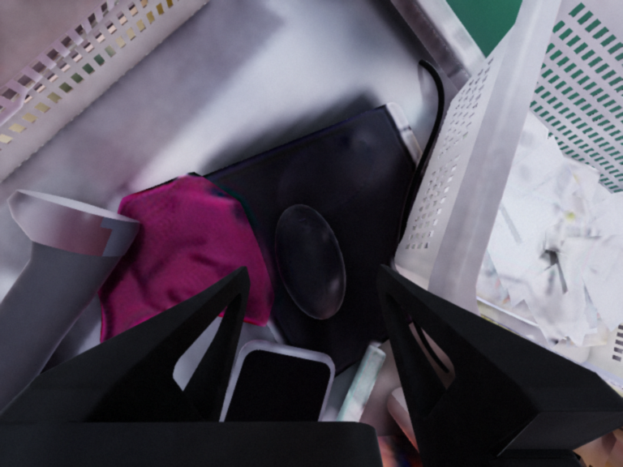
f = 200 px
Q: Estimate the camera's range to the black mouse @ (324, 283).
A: 167 mm
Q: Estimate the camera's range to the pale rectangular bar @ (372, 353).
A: 201 mm
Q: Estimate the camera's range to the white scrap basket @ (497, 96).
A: 126 mm
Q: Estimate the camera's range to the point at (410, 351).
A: 89 mm
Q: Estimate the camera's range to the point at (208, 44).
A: 190 mm
